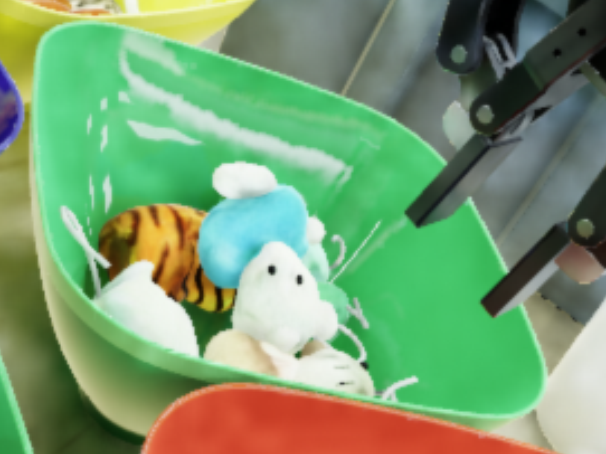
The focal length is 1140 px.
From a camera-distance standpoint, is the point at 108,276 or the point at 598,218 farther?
the point at 108,276

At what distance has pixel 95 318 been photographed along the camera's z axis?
0.335 m

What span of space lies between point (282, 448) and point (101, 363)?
0.202 ft

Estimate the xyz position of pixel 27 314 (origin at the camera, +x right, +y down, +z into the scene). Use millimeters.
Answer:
(-107, 34, 445)

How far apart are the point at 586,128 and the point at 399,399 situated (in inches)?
7.96

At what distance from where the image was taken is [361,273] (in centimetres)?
51.7

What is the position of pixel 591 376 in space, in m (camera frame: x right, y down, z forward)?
(0.132, 0.068, 0.515)

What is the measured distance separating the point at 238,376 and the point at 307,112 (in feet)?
0.663

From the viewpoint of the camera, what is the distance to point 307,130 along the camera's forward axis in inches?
20.50

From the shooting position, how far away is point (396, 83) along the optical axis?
0.625m

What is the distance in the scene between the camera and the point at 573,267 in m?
0.329

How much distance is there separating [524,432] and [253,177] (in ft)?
0.631

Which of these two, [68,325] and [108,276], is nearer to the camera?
[68,325]

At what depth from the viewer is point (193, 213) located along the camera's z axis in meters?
0.471

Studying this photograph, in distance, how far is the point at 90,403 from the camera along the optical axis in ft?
1.364

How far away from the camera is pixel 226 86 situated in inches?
19.78

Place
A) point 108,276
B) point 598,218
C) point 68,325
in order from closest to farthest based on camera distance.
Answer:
point 598,218 → point 68,325 → point 108,276

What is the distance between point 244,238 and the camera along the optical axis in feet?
1.449

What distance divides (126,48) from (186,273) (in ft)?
0.324

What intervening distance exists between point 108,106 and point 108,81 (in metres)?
0.010

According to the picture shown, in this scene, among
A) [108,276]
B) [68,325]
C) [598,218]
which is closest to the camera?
[598,218]

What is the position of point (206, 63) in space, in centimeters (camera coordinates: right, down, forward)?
(-4.1, -6.9, 49.5)
